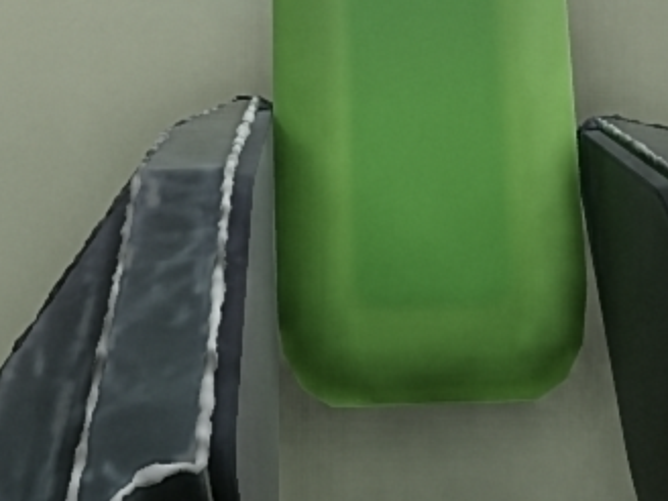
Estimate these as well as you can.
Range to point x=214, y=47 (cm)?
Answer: 12.0 cm.
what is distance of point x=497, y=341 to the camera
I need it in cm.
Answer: 9.3 cm.
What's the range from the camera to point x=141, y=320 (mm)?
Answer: 66 mm.
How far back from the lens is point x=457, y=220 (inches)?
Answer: 3.7 in.
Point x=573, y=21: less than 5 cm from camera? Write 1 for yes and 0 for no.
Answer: 0
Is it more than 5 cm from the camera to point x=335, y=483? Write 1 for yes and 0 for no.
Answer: 1
